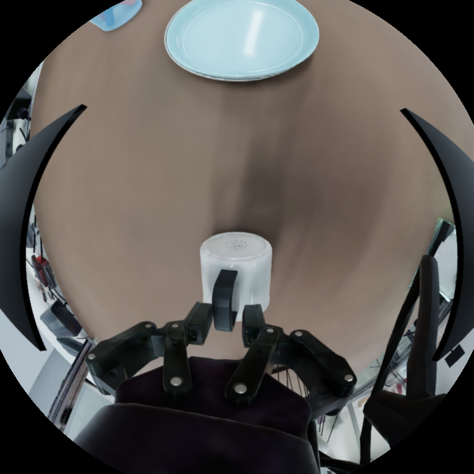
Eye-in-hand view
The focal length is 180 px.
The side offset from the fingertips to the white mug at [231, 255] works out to 0.2 centimetres right.
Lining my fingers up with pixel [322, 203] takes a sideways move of 12.5 centimetres right.
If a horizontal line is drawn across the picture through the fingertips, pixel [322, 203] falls above it.
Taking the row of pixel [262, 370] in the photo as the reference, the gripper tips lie above it.
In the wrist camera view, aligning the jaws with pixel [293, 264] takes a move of 9.4 centimetres right and 2.9 centimetres up.
